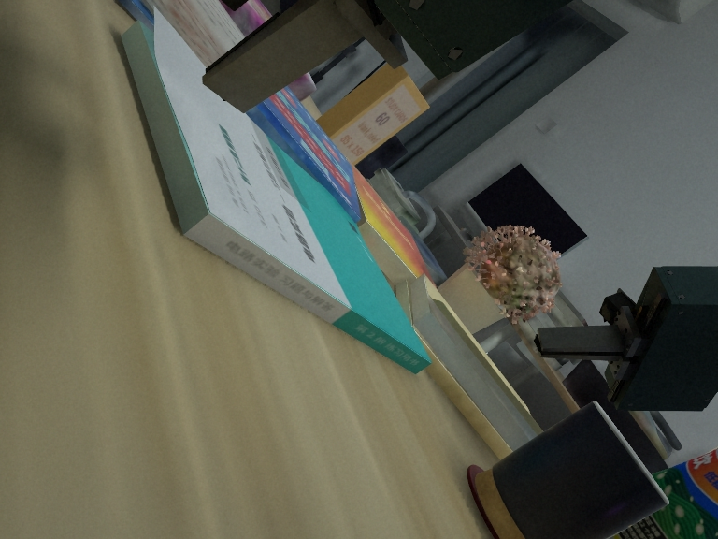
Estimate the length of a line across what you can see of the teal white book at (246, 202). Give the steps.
True size ≈ 26.0 cm
Edge pixels: (136, 85), (398, 364)
Size in pixels = √((398 − 136)² + (364 − 85)²) = 383 px
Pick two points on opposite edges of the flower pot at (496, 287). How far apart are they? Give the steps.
True size ≈ 11.6 cm
Edge pixels: (474, 239), (534, 317)
Size in pixels = √((534 − 474)² + (317 − 239)²) = 98 px
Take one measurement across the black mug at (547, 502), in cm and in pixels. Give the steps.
True size ≈ 10.3 cm
Edge pixels: (497, 534), (633, 450)
Size in pixels = √((633 − 497)² + (534 − 450)²) = 160 px
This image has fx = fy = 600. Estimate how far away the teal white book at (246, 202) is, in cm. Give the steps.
Depth = focal length × true size ÷ size in pixels = 600 × 26.0 ÷ 383 = 40.7 cm
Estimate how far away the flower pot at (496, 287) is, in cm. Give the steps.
Depth = focal length × true size ÷ size in pixels = 600 × 11.6 ÷ 98 = 71.0 cm
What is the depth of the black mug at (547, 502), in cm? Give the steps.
Depth = focal length × true size ÷ size in pixels = 600 × 10.3 ÷ 160 = 38.6 cm
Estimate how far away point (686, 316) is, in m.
0.48
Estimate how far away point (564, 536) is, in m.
0.39
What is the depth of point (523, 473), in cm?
40.3
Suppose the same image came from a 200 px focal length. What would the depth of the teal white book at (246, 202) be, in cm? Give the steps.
Depth = focal length × true size ÷ size in pixels = 200 × 26.0 ÷ 383 = 13.6 cm
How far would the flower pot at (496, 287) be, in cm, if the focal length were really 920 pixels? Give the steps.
Depth = focal length × true size ÷ size in pixels = 920 × 11.6 ÷ 98 = 108.9 cm
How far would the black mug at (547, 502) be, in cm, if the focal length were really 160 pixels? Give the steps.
Depth = focal length × true size ÷ size in pixels = 160 × 10.3 ÷ 160 = 10.3 cm
